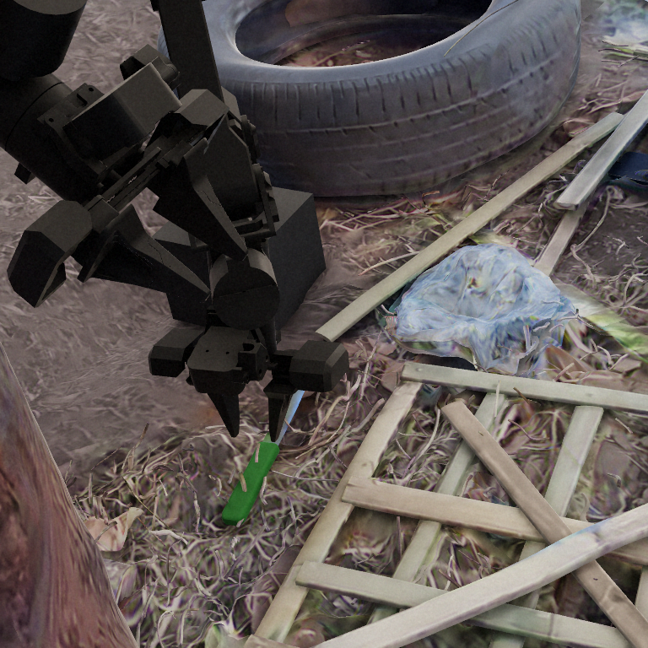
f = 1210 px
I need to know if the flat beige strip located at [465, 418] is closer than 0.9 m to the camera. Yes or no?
no
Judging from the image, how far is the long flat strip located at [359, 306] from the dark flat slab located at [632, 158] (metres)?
0.44 m
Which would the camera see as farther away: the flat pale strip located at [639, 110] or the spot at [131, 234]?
the flat pale strip located at [639, 110]
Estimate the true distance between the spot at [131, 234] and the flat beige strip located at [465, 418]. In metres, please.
0.54 m
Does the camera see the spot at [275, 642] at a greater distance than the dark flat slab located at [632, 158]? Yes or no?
no
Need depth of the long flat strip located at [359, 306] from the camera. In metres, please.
1.42 m
